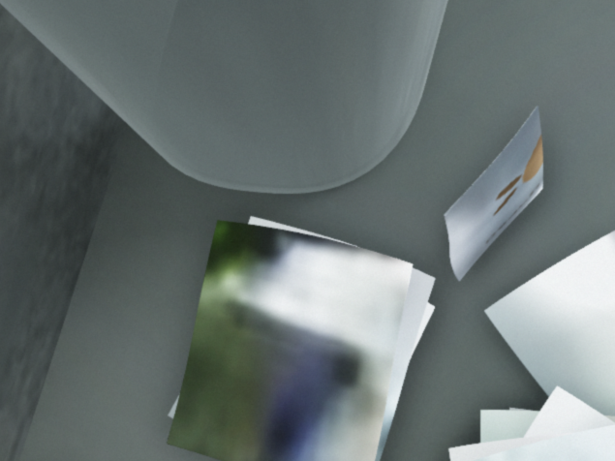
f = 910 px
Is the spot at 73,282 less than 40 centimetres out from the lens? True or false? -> True.
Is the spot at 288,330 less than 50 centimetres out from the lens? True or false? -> True.
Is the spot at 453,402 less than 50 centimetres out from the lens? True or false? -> True.
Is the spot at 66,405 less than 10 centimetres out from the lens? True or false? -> False.
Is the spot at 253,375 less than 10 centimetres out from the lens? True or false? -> False.
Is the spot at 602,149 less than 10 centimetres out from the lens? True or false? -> False.
